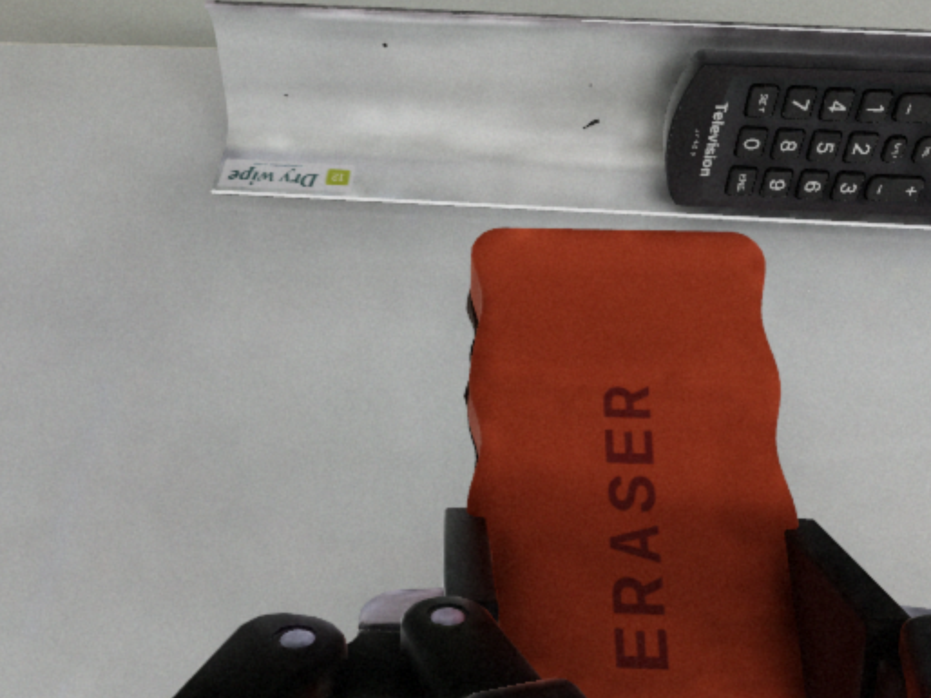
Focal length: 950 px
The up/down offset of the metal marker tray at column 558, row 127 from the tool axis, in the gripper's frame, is 7.6 cm up.
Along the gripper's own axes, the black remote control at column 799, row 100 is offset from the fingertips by 7.9 cm right, 8.4 cm up and 14.1 cm forward.
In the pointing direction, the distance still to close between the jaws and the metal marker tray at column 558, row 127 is 18.3 cm.
